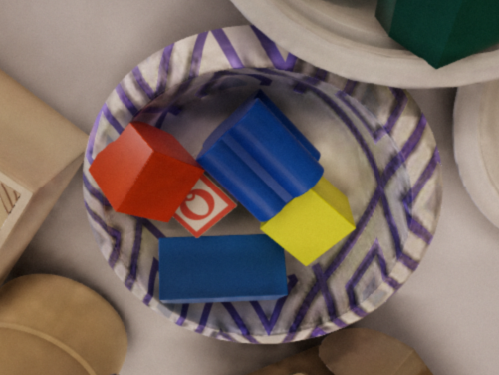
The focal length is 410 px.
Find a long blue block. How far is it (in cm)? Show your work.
Pixel: (198, 267)
Opposite edges: (159, 271), (285, 266)
Size in the image = sqrt((285 - 159)^2 + (271 - 266)^2) = 126 px
True size: about 5.8 cm
Depth = focal length * true size / size in the image = 410 * 5.8 / 126 = 18.9 cm
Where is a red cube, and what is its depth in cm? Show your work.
Pixel: (145, 184)
Opposite edges: (113, 140), (177, 209)
Size in the image = sqrt((177 - 113)^2 + (209 - 140)^2) = 94 px
True size: about 3.8 cm
Depth = focal length * true size / size in the image = 410 * 3.8 / 94 = 16.6 cm
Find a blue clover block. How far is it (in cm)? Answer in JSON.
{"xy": [252, 140], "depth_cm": 15.7}
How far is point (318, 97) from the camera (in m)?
0.174
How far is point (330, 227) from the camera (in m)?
0.177
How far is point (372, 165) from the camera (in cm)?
18.2
